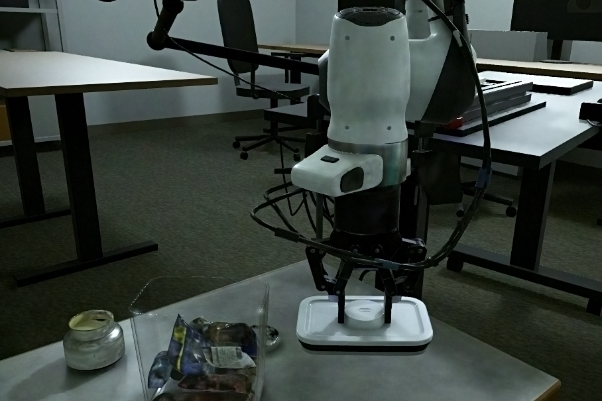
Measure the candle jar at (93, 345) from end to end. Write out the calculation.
Real size ≈ 9.0 cm
Edge pixels: (89, 310), (97, 370)
Size in the image = √((97 - 89)² + (370 - 310)²) = 61 px
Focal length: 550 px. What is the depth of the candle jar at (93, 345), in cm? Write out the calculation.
Distance = focal length · real size / size in the image = 550 · 9.0 / 61 = 81.1 cm
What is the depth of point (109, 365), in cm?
76.9
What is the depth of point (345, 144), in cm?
56.1
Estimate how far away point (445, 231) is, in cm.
257.5
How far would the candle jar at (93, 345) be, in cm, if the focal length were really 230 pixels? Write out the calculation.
Distance = focal length · real size / size in the image = 230 · 9.0 / 61 = 33.9 cm
